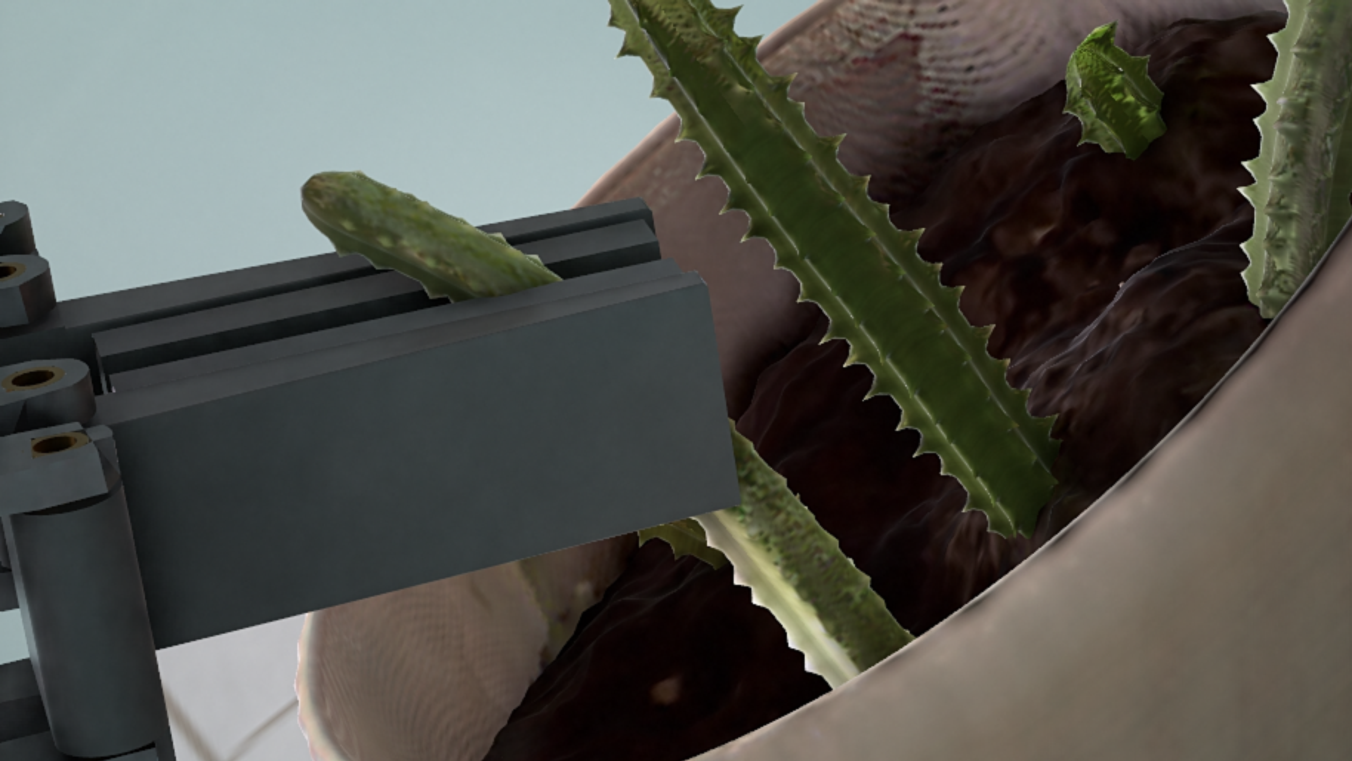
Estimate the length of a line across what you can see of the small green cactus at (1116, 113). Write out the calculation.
True size ≈ 1.5 cm
Edge pixels: (1089, 34), (1132, 159)
Apparent size = √((1132 - 1089)² + (159 - 34)²) = 132 px
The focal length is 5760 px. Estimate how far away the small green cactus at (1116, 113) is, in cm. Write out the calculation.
Distance = focal length × true size / apparent size = 5760 × 1.5 / 132 = 65.5 cm
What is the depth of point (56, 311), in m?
0.563
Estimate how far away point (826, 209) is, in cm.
57.6
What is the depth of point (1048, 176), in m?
0.650
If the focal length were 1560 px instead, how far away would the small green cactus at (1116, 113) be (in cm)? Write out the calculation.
Distance = focal length × true size / apparent size = 1560 × 1.5 / 132 = 17.7 cm
